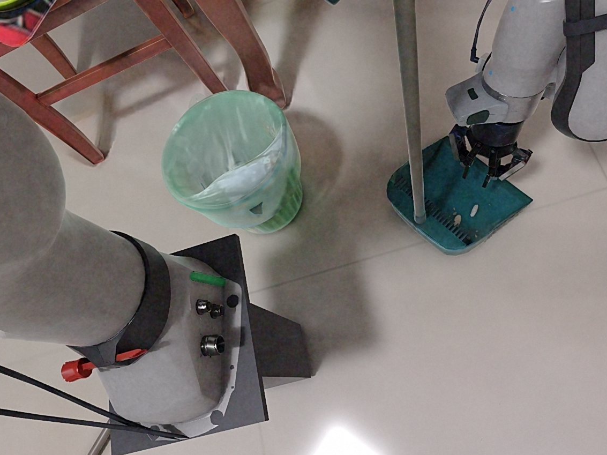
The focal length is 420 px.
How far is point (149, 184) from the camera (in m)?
1.091
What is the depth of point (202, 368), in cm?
44.8
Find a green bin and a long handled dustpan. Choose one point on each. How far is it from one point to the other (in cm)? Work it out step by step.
Green bin: pixel (234, 197), depth ≈ 74.2 cm
Long handled dustpan: pixel (422, 185), depth ≈ 66.2 cm
Gap in the image plane ≈ 31.5 cm
Depth gap = 74.2 − 66.2 = 8.0 cm
Distance = √(gap in the image plane² + depth gap²) = √(31.5² + 8.0²) = 32.5 cm
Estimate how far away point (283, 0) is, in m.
1.164
